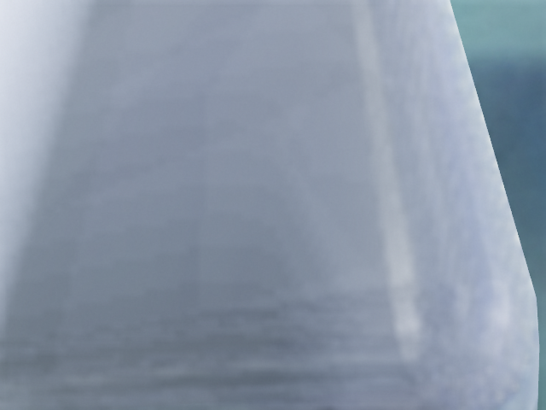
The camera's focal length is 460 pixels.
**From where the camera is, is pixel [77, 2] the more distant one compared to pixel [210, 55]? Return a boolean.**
True

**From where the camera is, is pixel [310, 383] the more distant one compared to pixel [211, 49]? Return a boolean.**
False

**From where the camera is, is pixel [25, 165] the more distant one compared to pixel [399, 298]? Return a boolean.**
True

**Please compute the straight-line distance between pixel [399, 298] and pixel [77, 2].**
About 0.090m.

